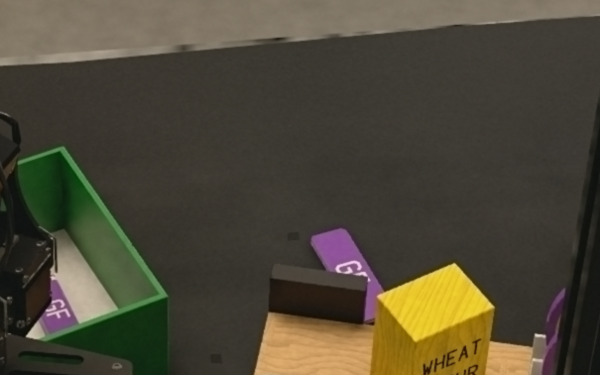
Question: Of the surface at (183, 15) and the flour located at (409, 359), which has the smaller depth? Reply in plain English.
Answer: The flour located at (409, 359) is closer to the camera.

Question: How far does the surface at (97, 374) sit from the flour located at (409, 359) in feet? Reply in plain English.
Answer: That's roughly 0.6 ft.

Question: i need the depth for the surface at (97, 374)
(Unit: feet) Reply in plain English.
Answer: Around 3.5 ft.

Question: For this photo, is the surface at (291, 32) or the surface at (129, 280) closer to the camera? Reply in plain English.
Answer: That's the surface at (129, 280).

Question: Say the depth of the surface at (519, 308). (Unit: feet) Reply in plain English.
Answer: The depth is 4.7 ft.

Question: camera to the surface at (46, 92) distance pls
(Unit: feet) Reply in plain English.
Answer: About 5.1 ft from the camera.

